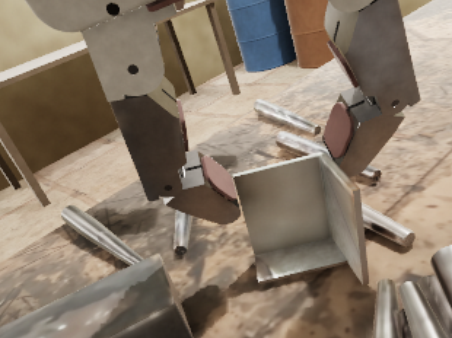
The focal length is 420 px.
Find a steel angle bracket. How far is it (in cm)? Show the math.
Pixel: (308, 236)
Edges: (290, 160), (317, 270)
Span in pixels = sqrt((317 - 290)^2 + (270 - 160)^2) = 113 px
Real span ≈ 8.2 cm
Distance = focal length * real span / span in pixels = 420 * 8.2 / 113 = 30.5 cm
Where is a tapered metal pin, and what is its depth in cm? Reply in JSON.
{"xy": [79, 223], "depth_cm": 44.2}
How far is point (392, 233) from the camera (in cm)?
30.1
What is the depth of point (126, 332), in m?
0.256
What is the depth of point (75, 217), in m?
0.453
